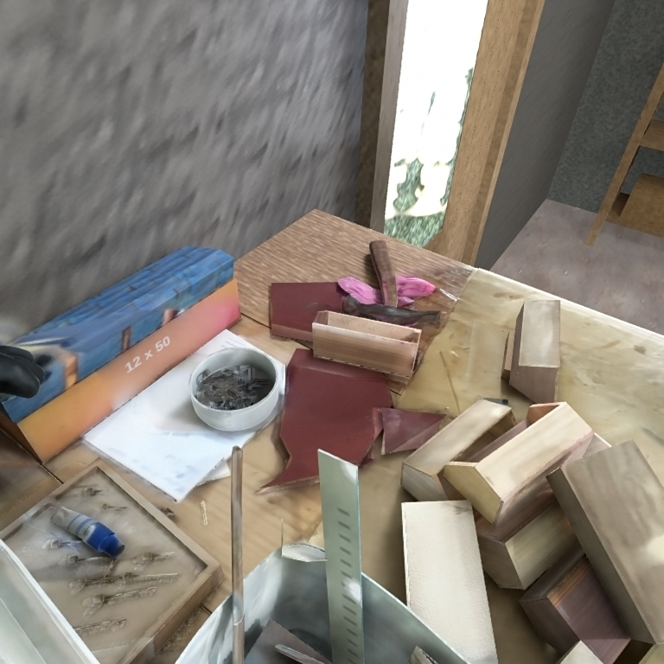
Is it the case that the ruler at (335,472) is closer to the camera than the dark red sandpaper sheet at (351,415)? Yes.
Is it the case that the cardboard box at (158,333) is closer to the camera than the beige box at (539,443)? No.
Is it the case that the spot at pixel (369,498) is closer to the camera than the spot at pixel (474,330)? Yes.
Is it the case that the spot at pixel (143,454) is closer to the camera than the spot at pixel (458,319)? Yes.
Is it the case that the spot at pixel (451,365) is closer to the camera than the spot at pixel (508,61)? Yes.
Camera distance of the spot at pixel (67,549) (inches)? Just the number. 16.2
Estimate the distance that separates the dark red sandpaper sheet at (351,415) and the ruler at (335,472). [inches] Just the number. 10.3
Give the 3D distance separating the beige box at (539,443) and the spot at pixel (474,330). [inches] Just the number. 10.0
